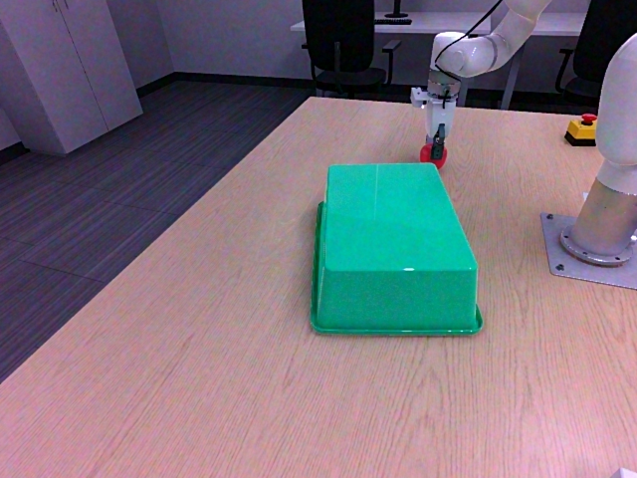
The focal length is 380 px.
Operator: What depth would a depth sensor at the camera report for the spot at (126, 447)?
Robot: ~52.2 centimeters
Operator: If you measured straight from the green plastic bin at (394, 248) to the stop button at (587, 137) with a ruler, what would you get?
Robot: ~91.7 centimeters
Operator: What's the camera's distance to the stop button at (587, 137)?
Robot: ~114.6 centimeters
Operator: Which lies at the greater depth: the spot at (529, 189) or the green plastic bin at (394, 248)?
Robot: the spot at (529, 189)
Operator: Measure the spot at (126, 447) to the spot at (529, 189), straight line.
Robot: ~102.3 centimeters
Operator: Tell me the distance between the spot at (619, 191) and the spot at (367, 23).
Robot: ~204.9 centimeters
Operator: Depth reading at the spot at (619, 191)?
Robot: ~67.2 centimeters
